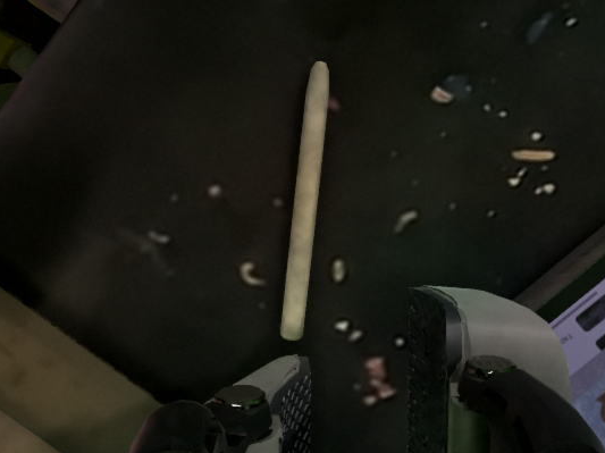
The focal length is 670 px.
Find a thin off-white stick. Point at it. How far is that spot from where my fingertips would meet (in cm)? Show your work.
Where the fingertips would meet: pixel (356, 383), depth: about 15.8 cm
Thin off-white stick: pixel (304, 196), depth: about 17.1 cm
Forward = object depth - fingertip depth = 17.1 - 15.8 = 1.3 cm
Right of the fingertips: about -1.3 cm
Down from the fingertips: about -4.4 cm
Straight-line distance = sqrt(forward^2 + right^2 + down^2) = sqrt(1.3^2 + (-1.3)^2 + (-4.4)^2) = 4.8 cm
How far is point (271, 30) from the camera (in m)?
0.170
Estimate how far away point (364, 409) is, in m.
0.187
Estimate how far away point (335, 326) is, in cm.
18.3
